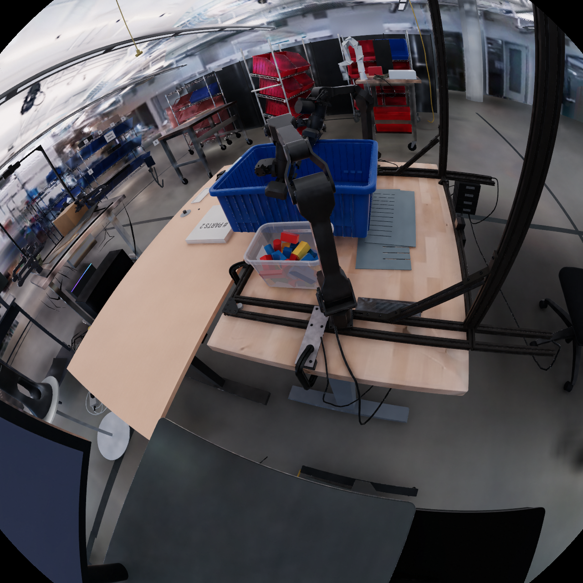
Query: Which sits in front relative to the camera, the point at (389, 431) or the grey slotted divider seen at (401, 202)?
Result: The grey slotted divider seen at (401, 202).
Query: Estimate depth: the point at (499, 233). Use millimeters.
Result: 1720 millimetres.
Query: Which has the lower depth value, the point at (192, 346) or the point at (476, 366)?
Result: The point at (192, 346).
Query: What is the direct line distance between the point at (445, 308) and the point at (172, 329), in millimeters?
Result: 905 millimetres.
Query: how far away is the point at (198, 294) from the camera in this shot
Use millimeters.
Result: 954 millimetres.
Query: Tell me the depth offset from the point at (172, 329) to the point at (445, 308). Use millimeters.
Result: -215 millimetres.
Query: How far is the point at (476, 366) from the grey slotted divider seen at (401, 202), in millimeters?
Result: 1033 millimetres.
